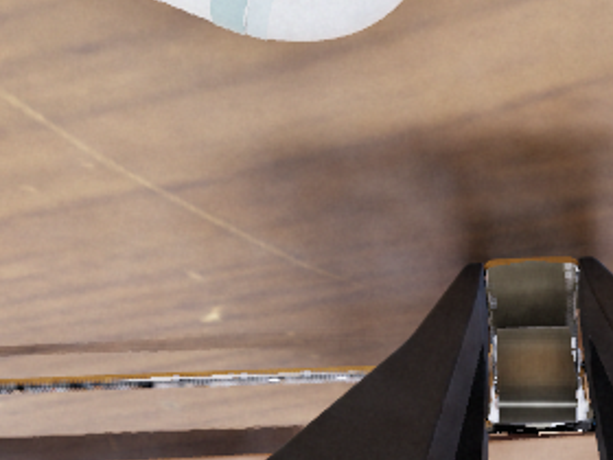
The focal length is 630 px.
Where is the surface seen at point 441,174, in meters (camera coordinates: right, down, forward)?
(0.023, -0.009, 0.101)

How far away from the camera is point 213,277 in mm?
132

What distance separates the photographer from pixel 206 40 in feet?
0.30

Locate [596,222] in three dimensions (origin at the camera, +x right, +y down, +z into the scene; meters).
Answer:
(0.051, -0.001, 0.101)

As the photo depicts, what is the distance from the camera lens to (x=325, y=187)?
0.357 ft

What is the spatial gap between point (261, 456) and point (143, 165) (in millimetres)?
83

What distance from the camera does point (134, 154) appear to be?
11.2 cm

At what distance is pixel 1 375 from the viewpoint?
17.1 cm

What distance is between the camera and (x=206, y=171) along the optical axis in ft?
0.37

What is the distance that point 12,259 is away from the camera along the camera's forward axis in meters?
0.14

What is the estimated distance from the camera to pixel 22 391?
15.0cm

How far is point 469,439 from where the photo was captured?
9.9cm

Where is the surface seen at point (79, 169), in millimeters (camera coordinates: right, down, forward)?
(-34, -11, 117)
